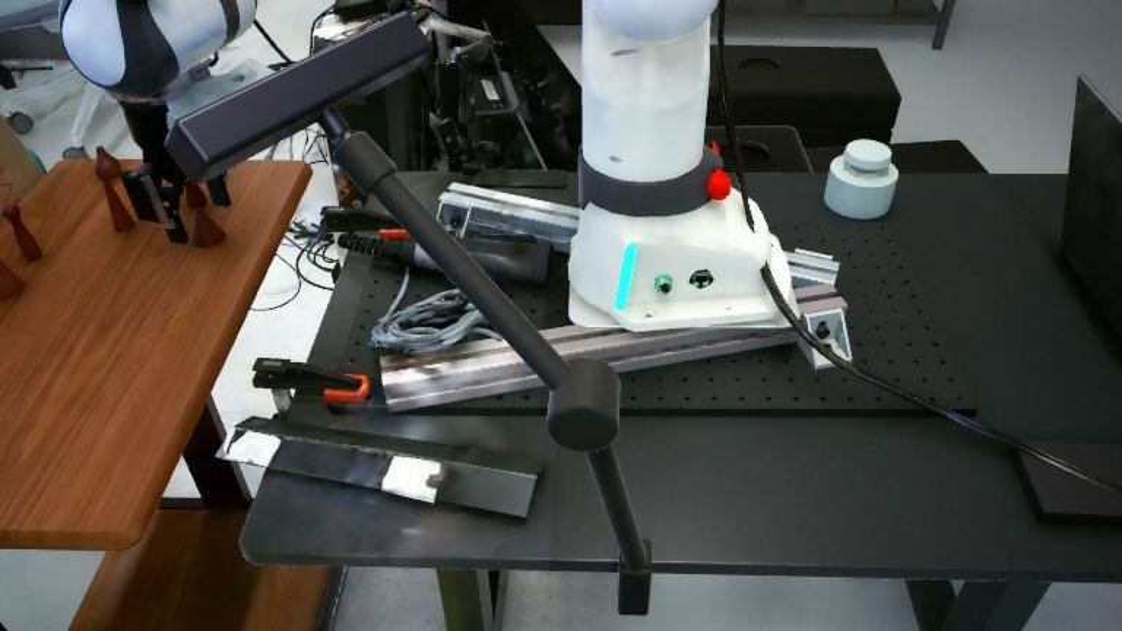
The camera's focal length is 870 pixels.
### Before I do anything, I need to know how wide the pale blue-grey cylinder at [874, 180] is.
Roughly 77 mm

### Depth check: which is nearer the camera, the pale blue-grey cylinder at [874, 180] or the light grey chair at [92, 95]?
The pale blue-grey cylinder

